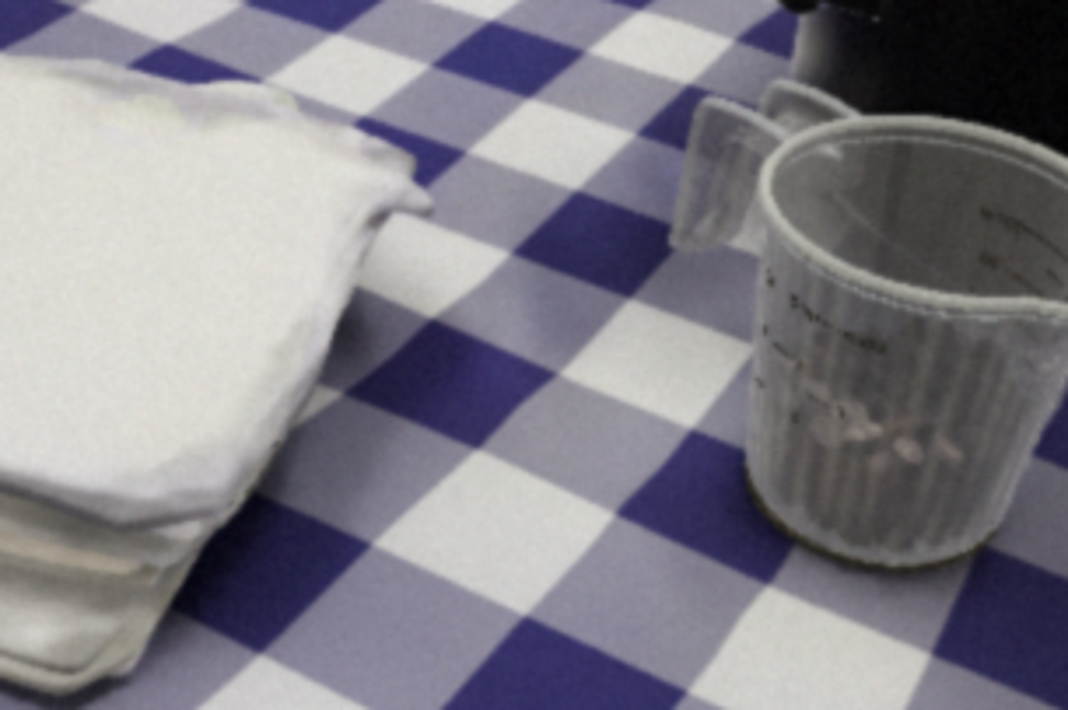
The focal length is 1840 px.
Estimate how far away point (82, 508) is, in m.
0.388
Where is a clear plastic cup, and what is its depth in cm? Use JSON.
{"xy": [933, 431], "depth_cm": 41.2}
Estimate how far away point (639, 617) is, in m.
0.424
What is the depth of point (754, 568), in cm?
44.1
